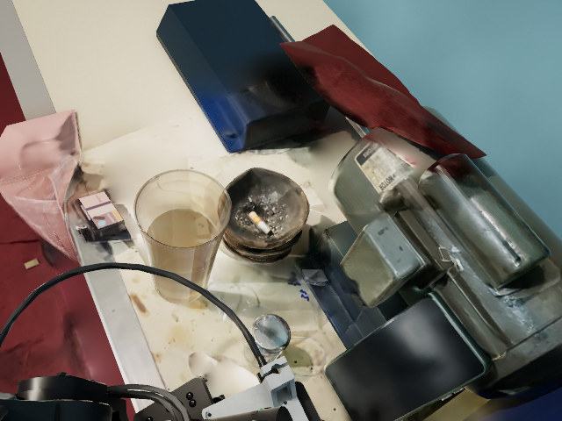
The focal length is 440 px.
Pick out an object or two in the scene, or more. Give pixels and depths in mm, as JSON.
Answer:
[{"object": "tall translucent cup", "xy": [182, 211], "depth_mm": 460}, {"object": "dark red cloth", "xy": [333, 50], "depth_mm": 548}, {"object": "pink plastic bag", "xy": [54, 155], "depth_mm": 554}, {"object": "cigarette pack", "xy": [96, 207], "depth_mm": 526}, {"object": "phone", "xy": [402, 384], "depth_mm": 423}]

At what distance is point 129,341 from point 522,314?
0.39 metres

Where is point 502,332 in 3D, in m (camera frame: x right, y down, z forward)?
(0.189, 0.104, 0.372)

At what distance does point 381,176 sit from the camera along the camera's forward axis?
1.456 ft

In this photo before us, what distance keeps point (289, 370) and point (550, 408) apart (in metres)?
0.21

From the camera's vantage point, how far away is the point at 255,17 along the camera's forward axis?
74.6cm

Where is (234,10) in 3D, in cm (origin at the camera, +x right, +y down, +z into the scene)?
(-7.8, -33.9, 74.3)

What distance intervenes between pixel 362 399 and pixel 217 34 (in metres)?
0.57

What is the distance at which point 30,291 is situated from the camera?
1370mm

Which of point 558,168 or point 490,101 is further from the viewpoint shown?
point 490,101

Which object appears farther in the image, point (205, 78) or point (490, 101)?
point (490, 101)

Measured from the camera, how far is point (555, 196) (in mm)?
688

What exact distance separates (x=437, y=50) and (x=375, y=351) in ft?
1.91

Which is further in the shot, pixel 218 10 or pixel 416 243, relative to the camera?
pixel 218 10

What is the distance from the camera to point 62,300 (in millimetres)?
1374

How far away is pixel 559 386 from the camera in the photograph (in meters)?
0.39

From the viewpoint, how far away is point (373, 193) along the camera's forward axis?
450mm

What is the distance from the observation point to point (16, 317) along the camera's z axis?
0.30 metres
